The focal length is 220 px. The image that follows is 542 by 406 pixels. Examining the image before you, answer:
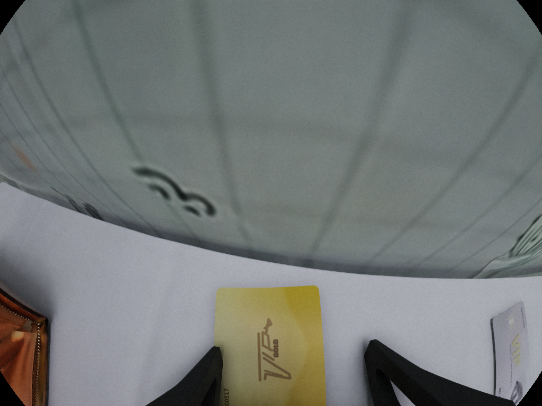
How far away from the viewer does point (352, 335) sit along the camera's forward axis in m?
0.09

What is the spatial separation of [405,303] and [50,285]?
10.02 inches

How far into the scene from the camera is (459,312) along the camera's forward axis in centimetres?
9.1

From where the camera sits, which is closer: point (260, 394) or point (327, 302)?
point (260, 394)

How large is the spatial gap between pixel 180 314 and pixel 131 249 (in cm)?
5.7

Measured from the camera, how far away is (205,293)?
11.0 centimetres

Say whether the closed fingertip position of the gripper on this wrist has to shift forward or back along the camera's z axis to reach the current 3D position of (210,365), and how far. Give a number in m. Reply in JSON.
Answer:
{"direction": "back", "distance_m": 0.018}

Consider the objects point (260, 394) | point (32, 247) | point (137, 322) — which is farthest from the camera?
point (32, 247)

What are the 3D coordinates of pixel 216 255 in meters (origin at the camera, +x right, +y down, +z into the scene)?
(-0.032, 0.030, 0.123)

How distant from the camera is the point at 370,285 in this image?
0.11 metres

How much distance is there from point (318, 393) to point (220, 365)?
4.9 centimetres

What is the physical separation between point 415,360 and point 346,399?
4.4 cm

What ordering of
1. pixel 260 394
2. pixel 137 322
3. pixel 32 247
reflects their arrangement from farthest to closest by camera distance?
1. pixel 32 247
2. pixel 137 322
3. pixel 260 394

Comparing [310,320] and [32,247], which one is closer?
[310,320]

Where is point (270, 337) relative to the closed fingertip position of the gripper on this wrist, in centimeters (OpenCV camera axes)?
(-1.3, -0.6, 0.9)

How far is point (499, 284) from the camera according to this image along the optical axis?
9.5 centimetres

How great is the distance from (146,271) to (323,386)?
11.9 centimetres

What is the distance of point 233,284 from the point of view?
113 mm

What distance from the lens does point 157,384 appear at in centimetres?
7.8

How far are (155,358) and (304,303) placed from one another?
88mm

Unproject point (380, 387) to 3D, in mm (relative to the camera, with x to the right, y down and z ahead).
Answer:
(49, 83, 65)

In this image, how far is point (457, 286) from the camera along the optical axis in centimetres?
10.1

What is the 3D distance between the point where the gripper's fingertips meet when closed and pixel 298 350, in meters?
0.005

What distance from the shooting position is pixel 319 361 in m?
0.09

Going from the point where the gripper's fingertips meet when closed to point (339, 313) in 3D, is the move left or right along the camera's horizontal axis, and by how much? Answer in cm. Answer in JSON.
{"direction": "right", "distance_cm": 2.4}

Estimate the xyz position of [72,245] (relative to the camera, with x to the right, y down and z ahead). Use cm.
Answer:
(-16.0, 3.4, 12.4)

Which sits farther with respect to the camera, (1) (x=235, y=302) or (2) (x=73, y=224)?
(2) (x=73, y=224)
